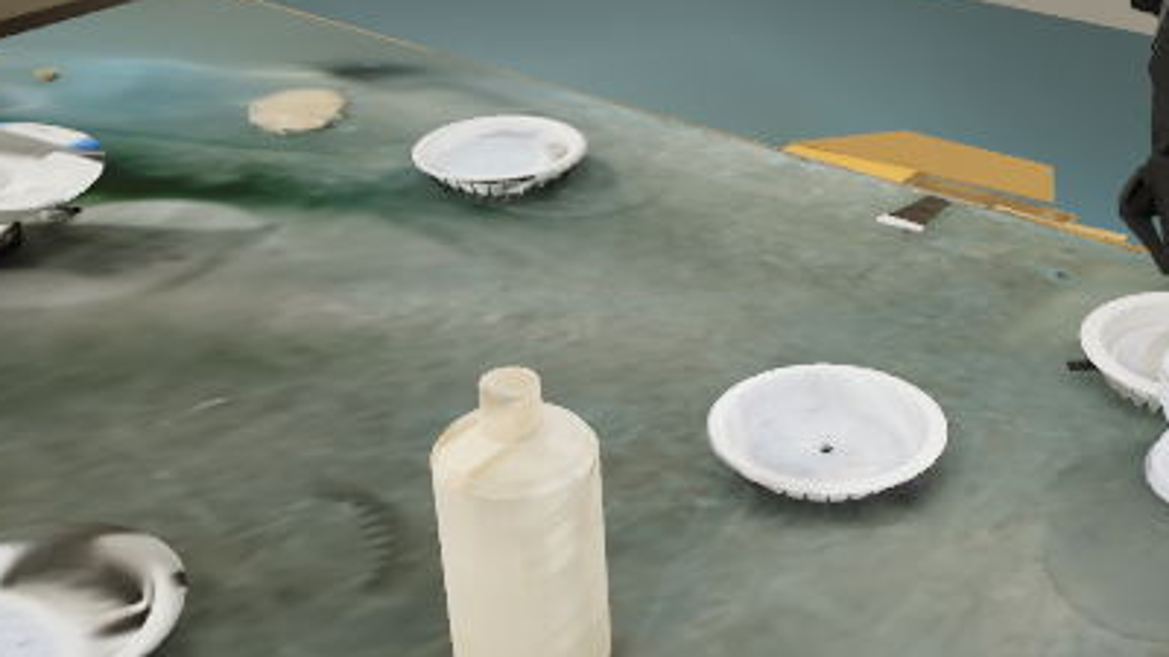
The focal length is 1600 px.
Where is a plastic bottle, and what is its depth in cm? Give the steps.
Location: (556, 602)
Edges: (444, 563), (604, 548)
Size in pixels = sqrt((604 - 444)^2 + (563 - 548)^2) = 161 px
Real size: about 8.8 cm
Depth = focal length * real size / size in pixels = 1600 * 8.8 / 161 = 87.5 cm
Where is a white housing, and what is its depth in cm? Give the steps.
Location: (834, 410)
Edges: (707, 438), (946, 438)
Size in pixels = 946 - 707 = 239 px
Real size: about 16.3 cm
Depth = focal length * real size / size in pixels = 1600 * 16.3 / 239 = 109.1 cm
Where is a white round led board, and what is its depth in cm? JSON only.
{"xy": [1150, 354], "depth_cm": 114.9}
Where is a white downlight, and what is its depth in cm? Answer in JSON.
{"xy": [10, 164], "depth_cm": 145.7}
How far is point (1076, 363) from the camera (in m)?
1.212
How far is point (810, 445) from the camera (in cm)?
112.7
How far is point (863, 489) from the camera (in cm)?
104.2
